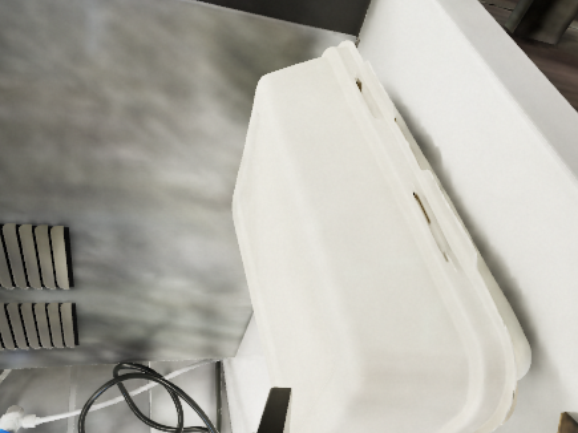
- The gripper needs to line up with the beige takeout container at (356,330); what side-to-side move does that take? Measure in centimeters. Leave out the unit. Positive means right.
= -2.0
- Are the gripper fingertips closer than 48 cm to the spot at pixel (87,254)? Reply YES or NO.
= YES.
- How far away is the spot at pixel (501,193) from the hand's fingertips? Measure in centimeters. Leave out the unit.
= 10.8
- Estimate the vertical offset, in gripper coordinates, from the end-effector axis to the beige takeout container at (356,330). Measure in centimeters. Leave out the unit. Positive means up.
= 2.7
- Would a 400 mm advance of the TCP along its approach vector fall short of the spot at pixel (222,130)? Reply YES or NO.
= NO.
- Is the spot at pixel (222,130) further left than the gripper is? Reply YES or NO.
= YES.
